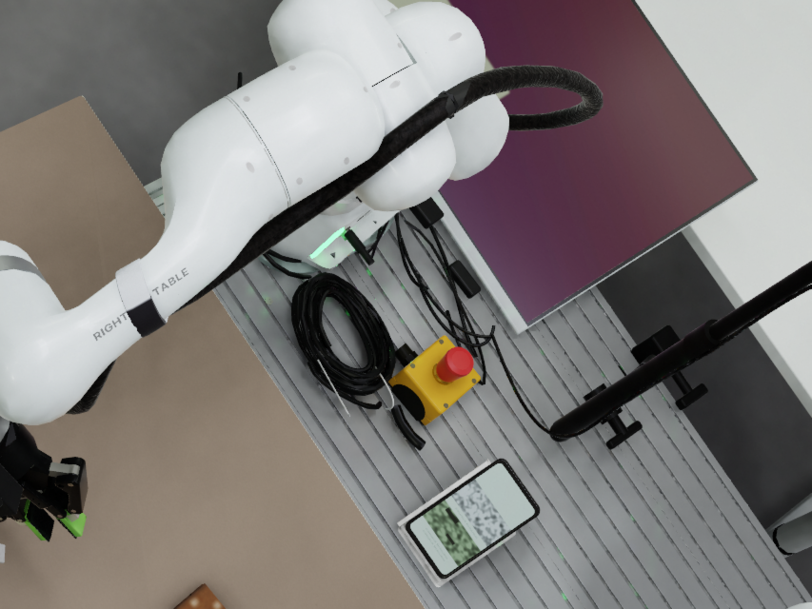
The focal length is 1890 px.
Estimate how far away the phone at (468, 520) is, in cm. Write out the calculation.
Physical size ≈ 14.6 cm
Endpoints: (422, 553), (523, 483)
Apparent size = √((523 − 422)² + (553 − 483)²) = 123 px
Distance from the camera = focal length × physical size ÷ apparent size = 1890 × 14.6 ÷ 123 = 224.3 cm
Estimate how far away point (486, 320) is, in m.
2.401
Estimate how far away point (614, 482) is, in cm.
238.6
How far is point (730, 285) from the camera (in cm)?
263.0
